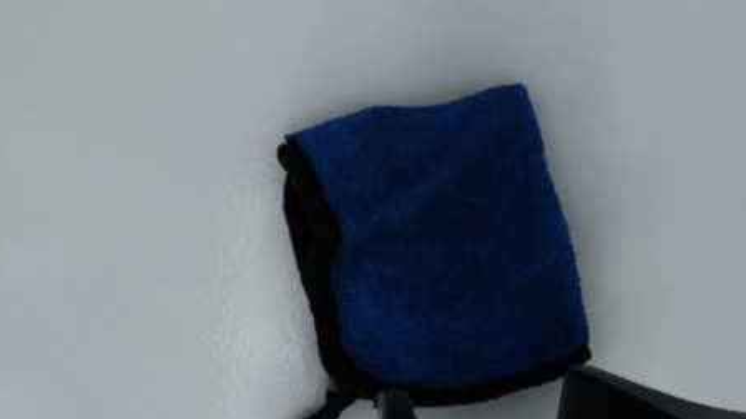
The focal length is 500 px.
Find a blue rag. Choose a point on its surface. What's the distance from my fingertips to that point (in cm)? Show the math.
Where the fingertips would meet: pixel (487, 409), depth ≈ 11.7 cm
Blue rag: pixel (384, 235), depth ≈ 17.3 cm
Forward = object depth − fingertip depth = 17.3 − 11.7 = 5.6 cm
Right of the fingertips ≈ -1.8 cm
Down from the fingertips ≈ -4.7 cm
Total distance = √(forward² + right² + down²) = √(5.6² + (-1.8)² + (-4.7)²) = 7.5 cm
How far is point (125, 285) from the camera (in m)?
0.189
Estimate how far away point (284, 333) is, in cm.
19.2
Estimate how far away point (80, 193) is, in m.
0.186
